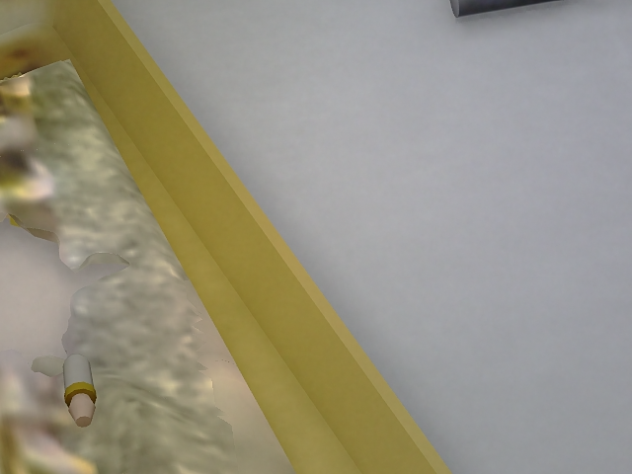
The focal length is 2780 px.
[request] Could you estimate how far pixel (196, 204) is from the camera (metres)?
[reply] 0.573 m
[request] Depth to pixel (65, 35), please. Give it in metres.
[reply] 0.615 m
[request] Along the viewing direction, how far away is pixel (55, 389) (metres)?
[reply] 0.528 m
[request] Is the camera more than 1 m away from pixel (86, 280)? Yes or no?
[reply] No
